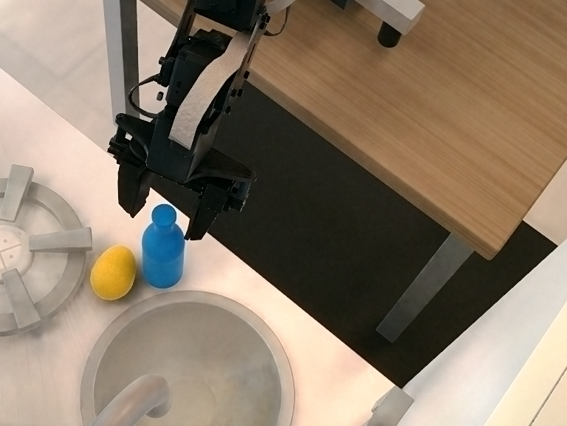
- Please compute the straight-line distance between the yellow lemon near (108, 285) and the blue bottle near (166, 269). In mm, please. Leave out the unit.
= 45
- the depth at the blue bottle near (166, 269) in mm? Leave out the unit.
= 628
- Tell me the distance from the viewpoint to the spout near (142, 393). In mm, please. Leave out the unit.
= 472
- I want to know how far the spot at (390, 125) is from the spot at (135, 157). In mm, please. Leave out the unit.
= 209
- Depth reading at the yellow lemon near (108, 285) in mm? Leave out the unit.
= 628
